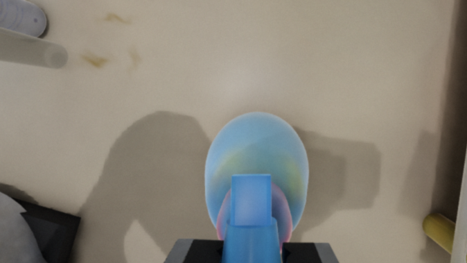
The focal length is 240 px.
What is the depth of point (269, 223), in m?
0.067
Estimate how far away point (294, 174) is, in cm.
12.8
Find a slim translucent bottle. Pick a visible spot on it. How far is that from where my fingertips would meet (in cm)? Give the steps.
Where the fingertips would meet: pixel (253, 258), depth ~ 8.1 cm
Slim translucent bottle: pixel (50, 53), depth ~ 22.9 cm
Forward = object depth - fingertip depth = 22.9 - 8.1 = 14.8 cm
Right of the fingertips ~ -19.6 cm
Down from the fingertips ~ -10.1 cm
Total distance = sqrt(forward**2 + right**2 + down**2) = sqrt(14.8**2 + (-19.6)**2 + (-10.1)**2) = 26.6 cm
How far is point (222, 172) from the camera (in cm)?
12.5
